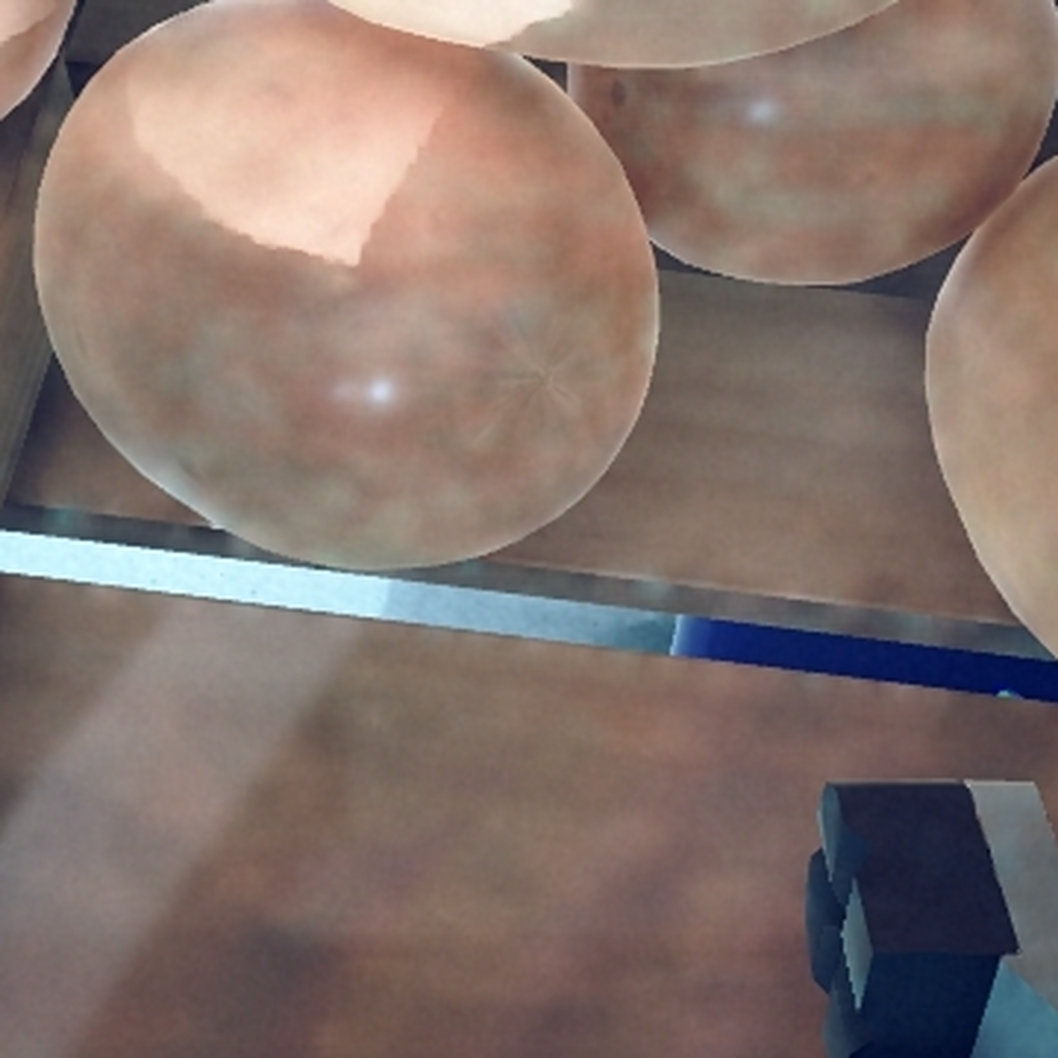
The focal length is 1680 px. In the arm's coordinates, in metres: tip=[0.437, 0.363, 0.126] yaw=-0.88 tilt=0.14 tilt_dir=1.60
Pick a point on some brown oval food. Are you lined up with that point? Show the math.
Brown oval food: at (245, 224)
Spot straight below the gripper: (430, 563)
Error right in the picture ≈ -0.015 m
Error up in the picture ≈ 0.034 m
Picture right, in the arm's axes = (cos(yaw), sin(yaw)) = (cos(-0.88), sin(-0.88)) = (0.637, -0.771)
Picture up, in the arm's axes = (-sin(yaw), cos(yaw)) = (0.771, 0.637)
Move = error right * picture right + error up * picture up = -0.015 * (0.637, -0.771) + 0.034 * (0.771, 0.637) = (0.017, 0.033) m
Target = tip + move = (0.437, 0.363) + (0.017, 0.033) = (0.454, 0.396) m
Length of the move = sqrt(0.017^2 + 0.033^2) = 0.037 m
Lined up (within 0.02 m)? 0.037 >= 0.02, so no
